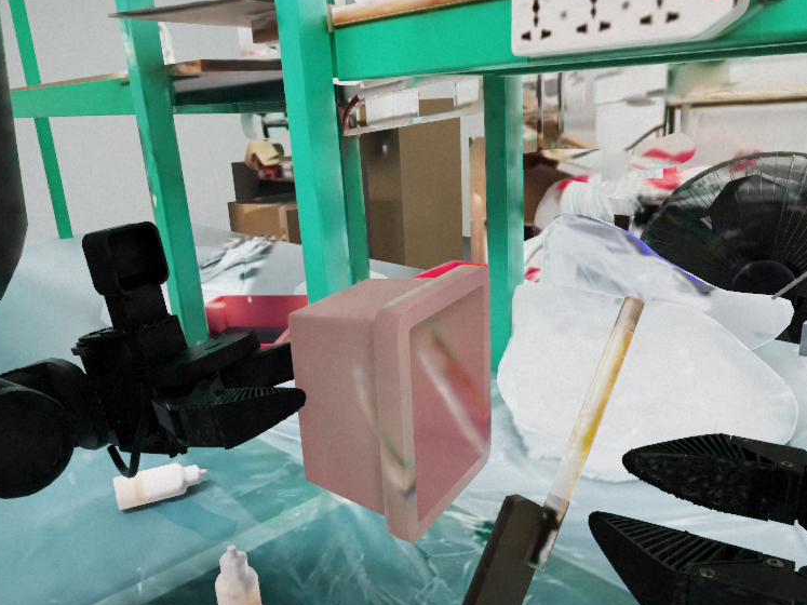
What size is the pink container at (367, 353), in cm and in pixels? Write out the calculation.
Real size ≈ 15.3 cm
Edge pixels: (386, 278), (415, 542)
Size in the image = √((415 − 386)² + (542 − 278)²) = 266 px
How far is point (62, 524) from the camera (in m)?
0.788
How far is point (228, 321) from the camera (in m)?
1.450
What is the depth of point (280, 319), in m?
1.431
